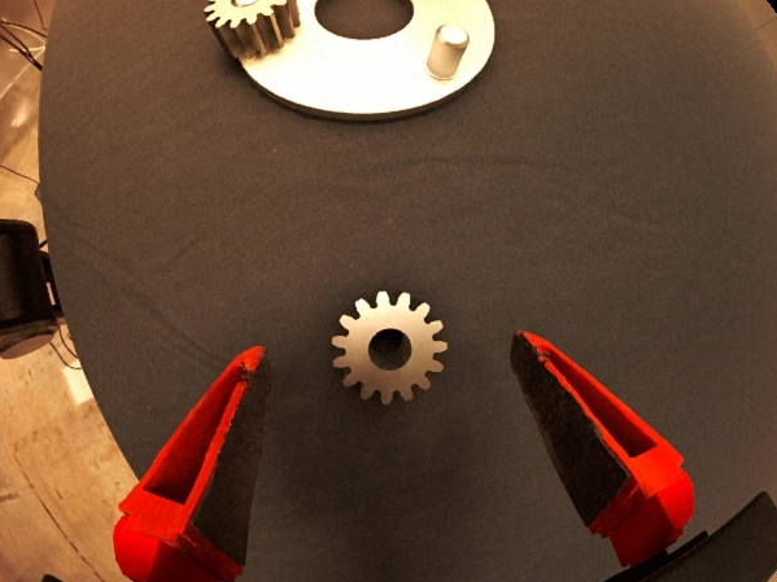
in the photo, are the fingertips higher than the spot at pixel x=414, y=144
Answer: No.
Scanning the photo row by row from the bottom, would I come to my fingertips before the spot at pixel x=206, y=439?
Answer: No.
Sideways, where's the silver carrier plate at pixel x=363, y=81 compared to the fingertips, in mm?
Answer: 6 mm to the left.
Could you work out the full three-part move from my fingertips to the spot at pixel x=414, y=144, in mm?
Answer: 16 mm to the right; 59 mm up; 78 mm forward.
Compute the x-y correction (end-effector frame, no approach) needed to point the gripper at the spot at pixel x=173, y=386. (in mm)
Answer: 104 mm to the left; 40 mm down.
